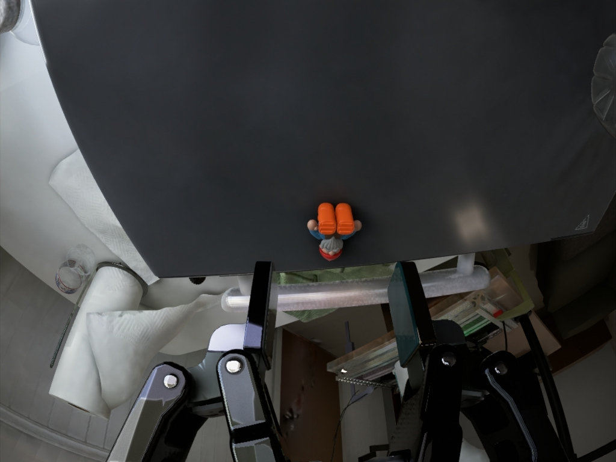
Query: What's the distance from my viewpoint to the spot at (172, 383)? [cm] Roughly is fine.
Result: Roughly 7 centimetres
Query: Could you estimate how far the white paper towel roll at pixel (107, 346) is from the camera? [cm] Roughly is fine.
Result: Roughly 35 centimetres
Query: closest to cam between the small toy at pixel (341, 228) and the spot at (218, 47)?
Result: The spot at (218, 47)
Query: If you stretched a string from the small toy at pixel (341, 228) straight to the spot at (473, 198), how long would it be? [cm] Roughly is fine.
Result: Roughly 7 centimetres
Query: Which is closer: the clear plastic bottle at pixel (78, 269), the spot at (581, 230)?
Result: The spot at (581, 230)
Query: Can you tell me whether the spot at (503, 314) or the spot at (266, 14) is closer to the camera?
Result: The spot at (266, 14)
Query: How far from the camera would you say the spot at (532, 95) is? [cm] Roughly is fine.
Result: Roughly 9 centimetres
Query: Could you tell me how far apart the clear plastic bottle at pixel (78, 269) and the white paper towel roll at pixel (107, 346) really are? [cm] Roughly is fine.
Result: Roughly 16 centimetres
